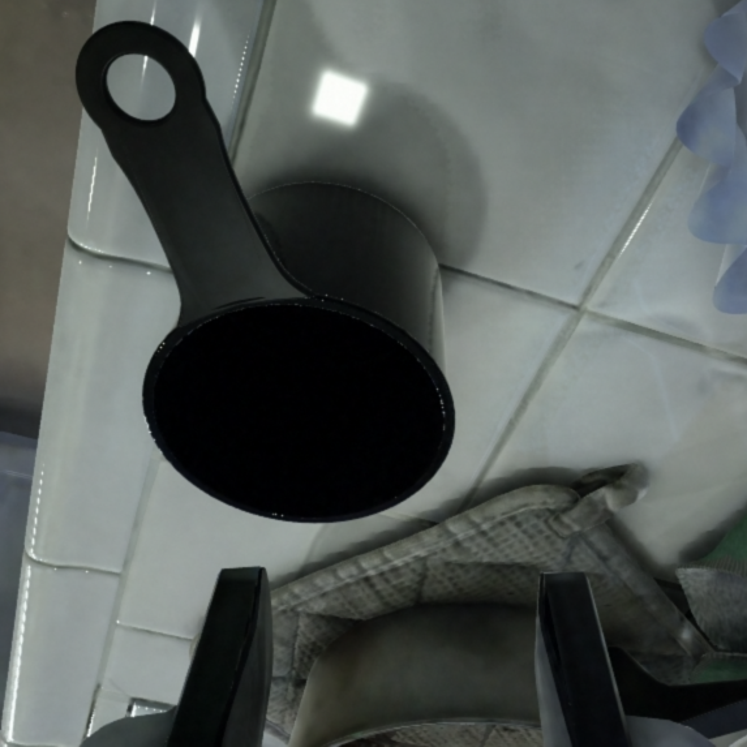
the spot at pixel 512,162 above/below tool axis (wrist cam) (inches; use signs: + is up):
+1.5
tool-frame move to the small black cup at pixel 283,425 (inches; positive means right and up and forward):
(-1.5, -1.5, +4.7)
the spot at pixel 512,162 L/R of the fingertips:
right
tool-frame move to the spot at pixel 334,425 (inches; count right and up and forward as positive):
(-0.9, -1.6, +4.8)
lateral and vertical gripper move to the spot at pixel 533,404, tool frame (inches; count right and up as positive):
(+1.6, -1.9)
